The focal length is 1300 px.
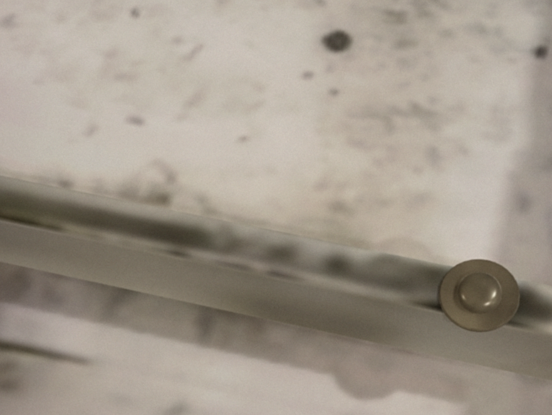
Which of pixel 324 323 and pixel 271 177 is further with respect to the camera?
pixel 271 177

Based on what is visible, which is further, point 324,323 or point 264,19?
point 264,19

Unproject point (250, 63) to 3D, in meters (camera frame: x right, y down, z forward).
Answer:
(-0.007, -0.039, 0.354)

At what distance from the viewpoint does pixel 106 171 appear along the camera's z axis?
1.119 ft

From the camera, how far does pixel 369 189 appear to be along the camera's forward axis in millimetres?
330

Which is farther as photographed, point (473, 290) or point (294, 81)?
point (294, 81)

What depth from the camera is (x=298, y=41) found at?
35.6 cm

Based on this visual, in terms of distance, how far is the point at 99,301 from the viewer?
321 mm

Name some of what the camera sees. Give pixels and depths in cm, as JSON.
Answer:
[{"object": "grey metal rail", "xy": [182, 262], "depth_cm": 29.8}]

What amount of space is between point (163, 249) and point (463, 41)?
10.7 cm

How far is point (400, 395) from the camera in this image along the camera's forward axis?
300mm

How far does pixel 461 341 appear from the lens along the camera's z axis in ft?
0.96

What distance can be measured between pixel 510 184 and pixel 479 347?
2.03 inches

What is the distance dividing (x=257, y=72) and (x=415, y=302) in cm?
9.5

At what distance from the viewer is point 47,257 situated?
318mm

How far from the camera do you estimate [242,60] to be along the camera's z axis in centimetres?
35.5

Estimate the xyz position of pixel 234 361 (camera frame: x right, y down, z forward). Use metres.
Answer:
(-0.010, 0.037, 0.309)

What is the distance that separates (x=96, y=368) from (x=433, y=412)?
0.08 meters
